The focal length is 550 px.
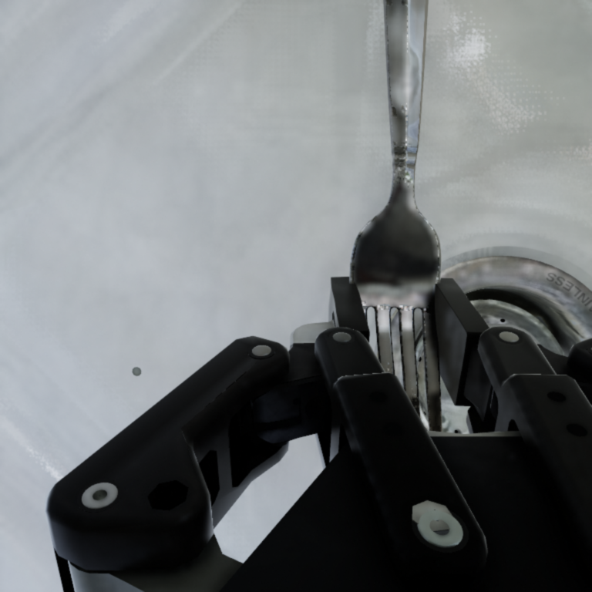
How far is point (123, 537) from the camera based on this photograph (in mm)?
76

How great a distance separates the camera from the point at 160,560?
0.254 ft

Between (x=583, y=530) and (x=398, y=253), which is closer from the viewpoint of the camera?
(x=583, y=530)

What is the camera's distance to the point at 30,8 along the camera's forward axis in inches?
8.08

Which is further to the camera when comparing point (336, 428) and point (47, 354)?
point (47, 354)

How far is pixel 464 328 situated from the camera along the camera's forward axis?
13.5 centimetres

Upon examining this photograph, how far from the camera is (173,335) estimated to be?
23.9 centimetres

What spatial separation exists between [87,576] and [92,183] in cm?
18.9

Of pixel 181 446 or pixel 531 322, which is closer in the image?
pixel 181 446

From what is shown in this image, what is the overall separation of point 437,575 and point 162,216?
0.199 metres

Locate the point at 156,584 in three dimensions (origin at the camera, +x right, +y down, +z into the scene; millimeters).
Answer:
(-19, 40, 77)

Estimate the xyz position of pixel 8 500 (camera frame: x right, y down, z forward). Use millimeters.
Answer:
(-113, 80, 217)

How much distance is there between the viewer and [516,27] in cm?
23.7

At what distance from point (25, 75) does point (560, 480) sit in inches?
9.12

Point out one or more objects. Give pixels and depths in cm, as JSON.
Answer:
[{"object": "fork", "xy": [405, 279], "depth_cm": 16.1}]

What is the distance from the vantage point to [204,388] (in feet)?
0.347

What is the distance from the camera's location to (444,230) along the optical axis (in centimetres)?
24.2
